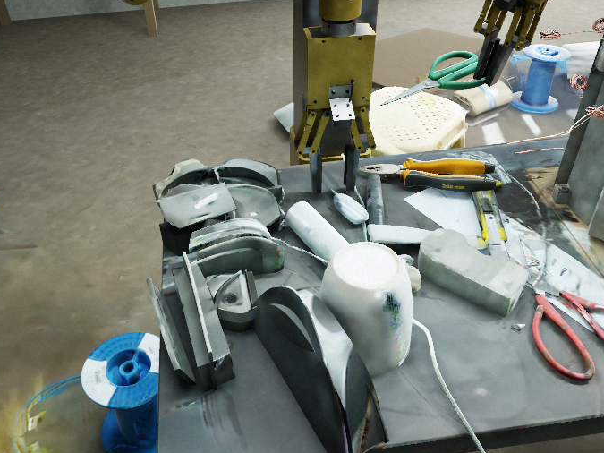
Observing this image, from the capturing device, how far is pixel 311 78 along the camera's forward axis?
0.68 metres

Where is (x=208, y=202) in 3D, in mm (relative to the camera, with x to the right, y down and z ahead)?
(-119, -30, 691)

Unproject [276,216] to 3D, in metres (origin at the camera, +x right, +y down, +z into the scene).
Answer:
(-0.034, -0.014, 0.725)

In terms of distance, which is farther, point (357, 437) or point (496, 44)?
point (496, 44)

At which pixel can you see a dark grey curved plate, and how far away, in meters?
[319,338], 0.519 meters

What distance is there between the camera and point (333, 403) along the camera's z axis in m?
0.49

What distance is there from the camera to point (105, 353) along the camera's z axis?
1391 millimetres

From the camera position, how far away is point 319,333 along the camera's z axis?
1.717ft

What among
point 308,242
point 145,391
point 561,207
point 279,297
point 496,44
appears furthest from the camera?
point 145,391

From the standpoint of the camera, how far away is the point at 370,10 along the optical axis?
1018 millimetres

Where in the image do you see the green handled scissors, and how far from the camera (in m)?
(437, 78), 0.911 m

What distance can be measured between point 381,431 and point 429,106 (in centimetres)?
138.5

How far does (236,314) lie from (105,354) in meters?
0.92

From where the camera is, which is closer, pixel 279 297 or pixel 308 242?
pixel 279 297

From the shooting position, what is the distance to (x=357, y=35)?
2.149 feet

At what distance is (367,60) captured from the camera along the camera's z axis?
67.7cm

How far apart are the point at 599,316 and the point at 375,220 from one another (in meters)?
0.27

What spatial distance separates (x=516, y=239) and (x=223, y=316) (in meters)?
0.39

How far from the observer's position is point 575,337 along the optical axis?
605 millimetres
